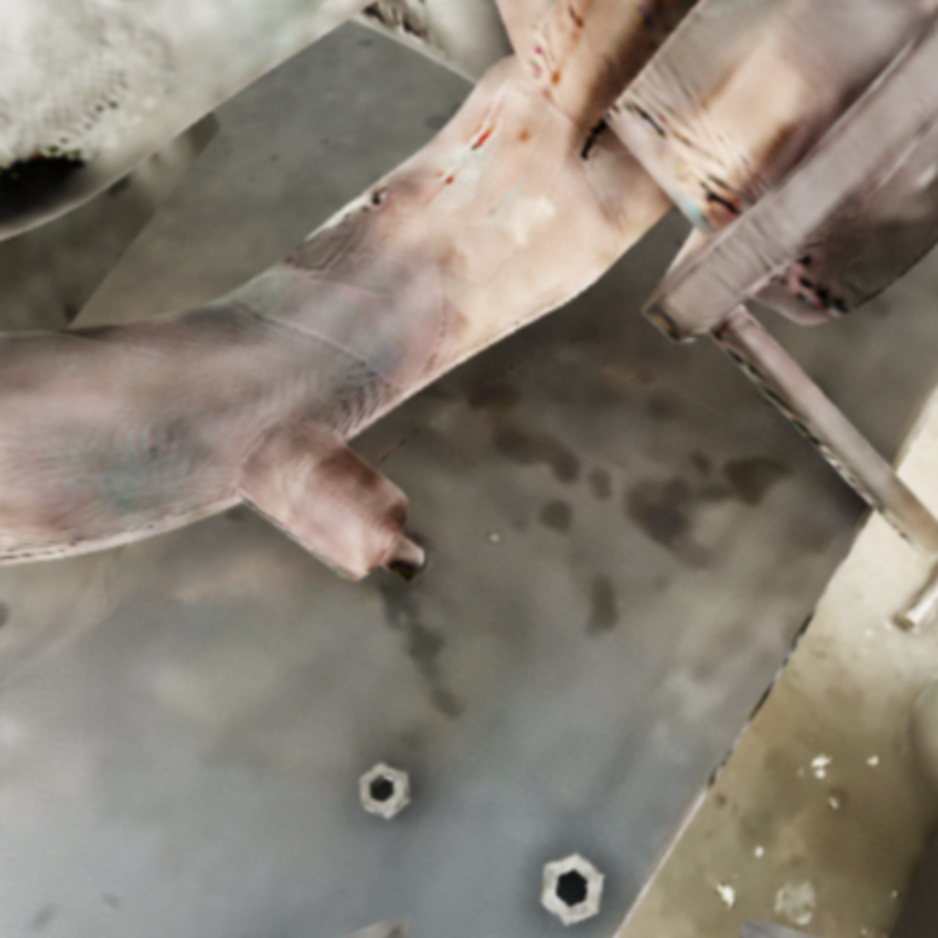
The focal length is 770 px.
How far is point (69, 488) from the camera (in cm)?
11.8
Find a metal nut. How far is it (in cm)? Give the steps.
Position in the image: (594, 883)
Edge pixels: (543, 888), (601, 888)
Span in pixels = 601 - 543 = 58 px
Physical span ~ 1.1 cm
Distance = focal length * physical span / span in pixels = 770 * 1.1 / 58 = 14.6 cm
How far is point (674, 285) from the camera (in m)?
0.152
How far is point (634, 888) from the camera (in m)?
0.150
